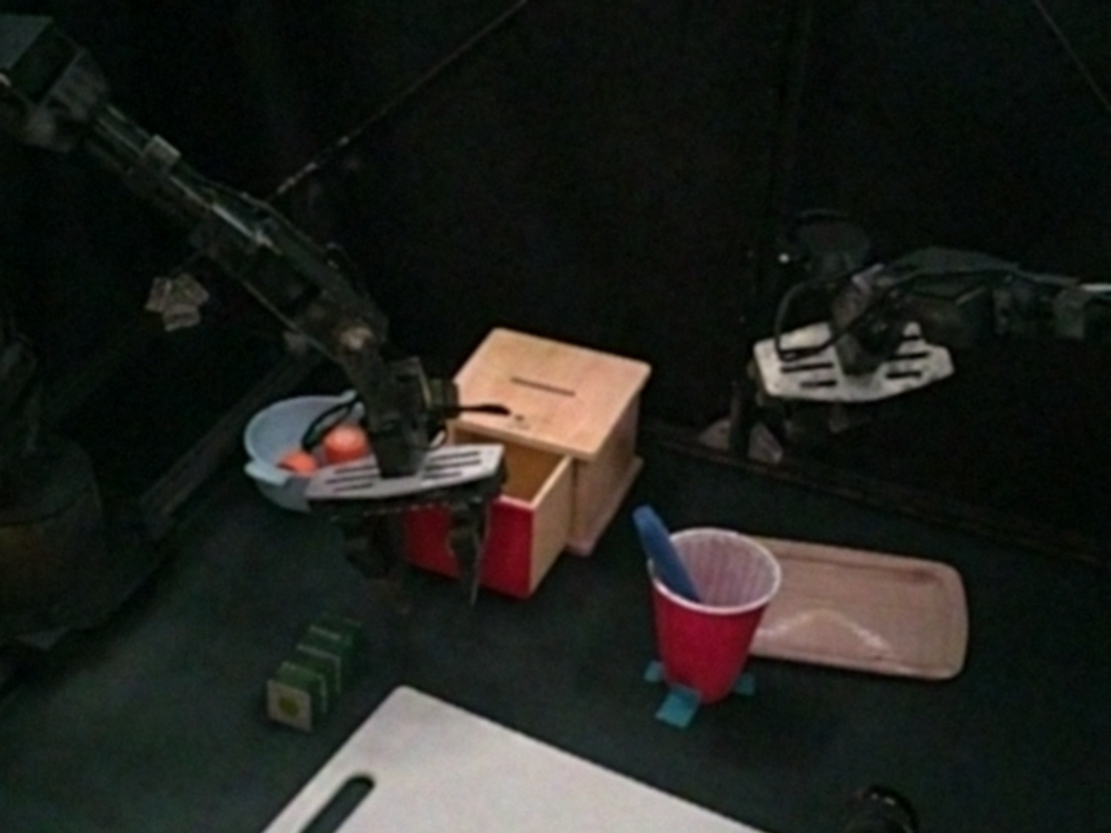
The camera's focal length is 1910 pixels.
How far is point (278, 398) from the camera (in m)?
1.797
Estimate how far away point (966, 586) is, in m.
1.602
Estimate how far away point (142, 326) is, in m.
1.869
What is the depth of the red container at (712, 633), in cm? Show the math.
Physical size: about 13.0 cm
Endpoints: (710, 700), (716, 531)
Apparent size = sqrt((716 - 710)^2 + (700 - 531)^2) = 169 px
Distance from the camera = focal length * physical size / apparent size = 1910 * 13.0 / 169 = 146.9 cm
